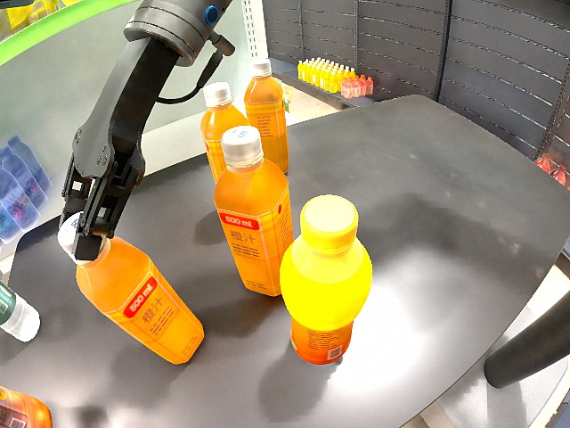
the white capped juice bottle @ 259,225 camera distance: 9.6 in
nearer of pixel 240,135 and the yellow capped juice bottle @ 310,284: the yellow capped juice bottle @ 310,284
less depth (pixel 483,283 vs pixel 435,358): pixel 435,358
